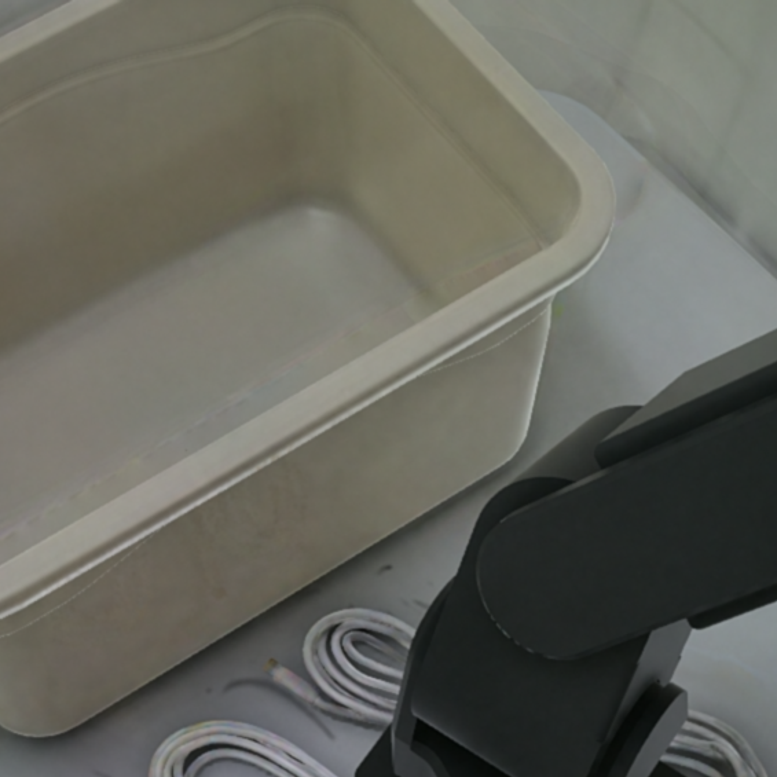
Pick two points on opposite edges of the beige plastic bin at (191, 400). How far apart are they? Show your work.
True size ≈ 25.2 cm
Edge pixels: (19, 28), (346, 561)
Size in the image = √((346 - 19)² + (561 - 28)²) = 625 px
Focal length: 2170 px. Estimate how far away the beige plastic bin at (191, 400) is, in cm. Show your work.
Depth = focal length · true size / size in the image = 2170 · 25.2 / 625 = 87.5 cm
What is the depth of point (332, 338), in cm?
97.8
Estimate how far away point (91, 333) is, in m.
0.986
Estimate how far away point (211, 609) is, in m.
0.868
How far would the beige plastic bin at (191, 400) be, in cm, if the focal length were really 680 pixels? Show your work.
Depth = focal length · true size / size in the image = 680 · 25.2 / 625 = 27.4 cm
